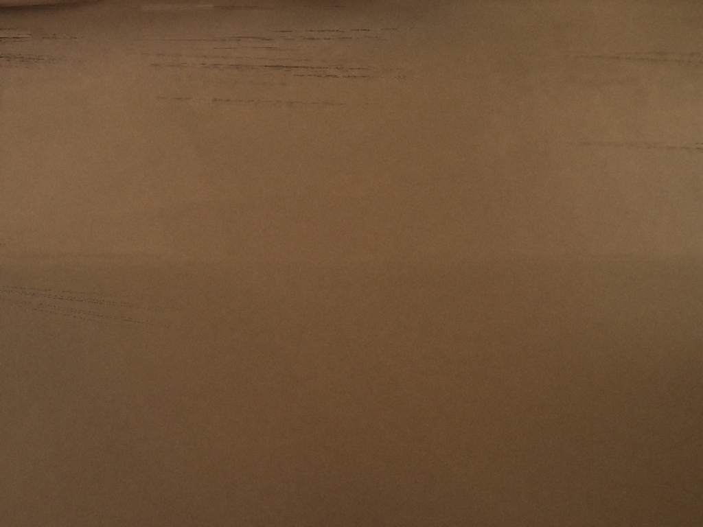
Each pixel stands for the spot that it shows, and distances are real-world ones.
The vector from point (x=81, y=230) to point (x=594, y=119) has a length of 10 cm.
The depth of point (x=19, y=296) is 32 cm.
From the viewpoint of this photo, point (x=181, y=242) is 31 cm away.
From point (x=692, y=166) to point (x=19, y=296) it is 13 cm.
